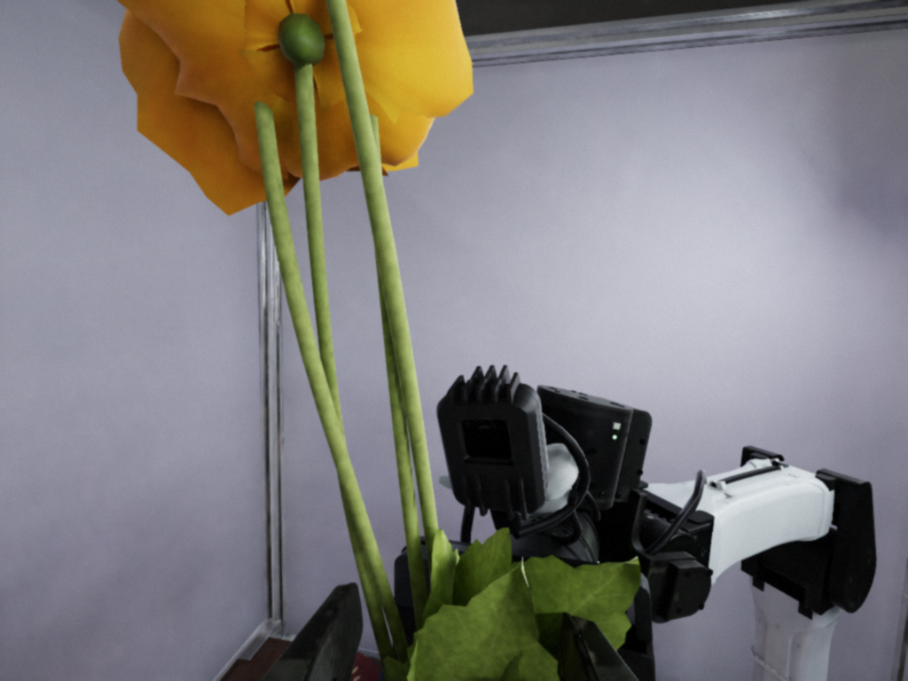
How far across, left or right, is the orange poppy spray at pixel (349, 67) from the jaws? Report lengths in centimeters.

I'd say 1.5 cm to the left.

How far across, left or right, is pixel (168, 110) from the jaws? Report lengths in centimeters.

I'd say 5.8 cm to the left.

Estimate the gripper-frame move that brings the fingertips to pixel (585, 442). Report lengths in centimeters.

It's 6.9 cm to the right, 4.0 cm down and 12.4 cm forward in the gripper's frame.

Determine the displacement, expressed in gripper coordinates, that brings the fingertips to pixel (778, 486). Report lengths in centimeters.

In the end effector's own frame, reaching pixel (778, 486) takes a move of 26.5 cm to the right, 14.1 cm down and 21.3 cm forward.

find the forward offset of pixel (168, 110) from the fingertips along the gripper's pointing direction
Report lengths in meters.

Roughly 0.028 m.

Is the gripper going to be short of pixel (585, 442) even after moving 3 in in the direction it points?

yes

